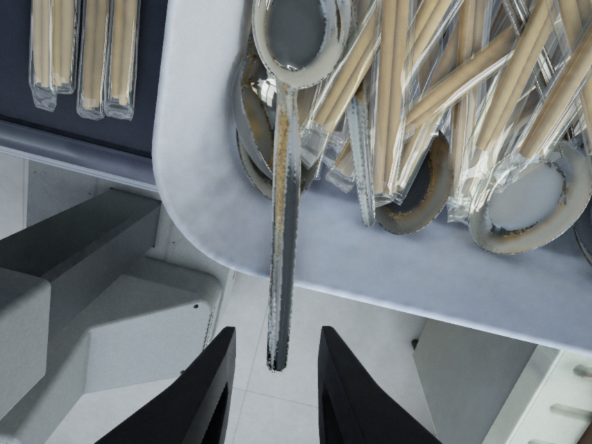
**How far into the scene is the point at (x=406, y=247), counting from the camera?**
168 millimeters

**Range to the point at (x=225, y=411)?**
97 millimeters

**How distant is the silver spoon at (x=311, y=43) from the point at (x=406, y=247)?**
100 millimeters

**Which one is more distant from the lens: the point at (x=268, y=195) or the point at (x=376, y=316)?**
the point at (x=376, y=316)

